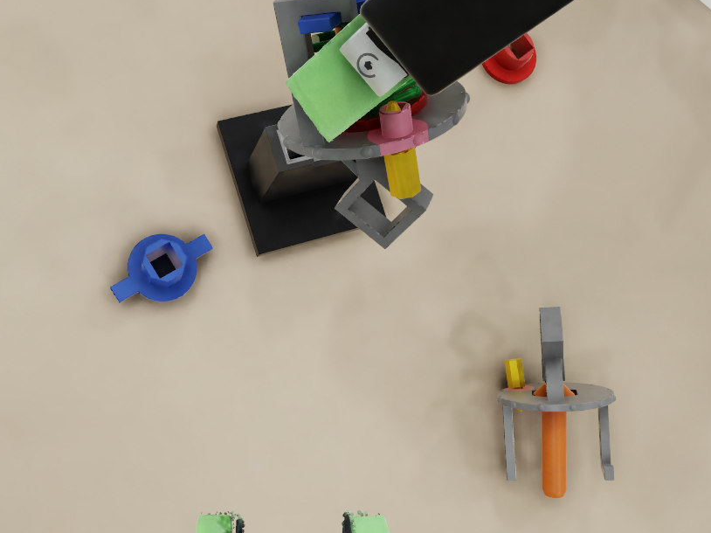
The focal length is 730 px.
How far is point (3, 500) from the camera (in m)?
0.39
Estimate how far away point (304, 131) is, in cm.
23.3
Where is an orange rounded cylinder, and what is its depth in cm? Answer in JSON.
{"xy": [551, 488], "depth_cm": 43.2}
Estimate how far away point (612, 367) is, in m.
0.48
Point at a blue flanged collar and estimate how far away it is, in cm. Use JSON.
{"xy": [148, 252], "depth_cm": 39.6}
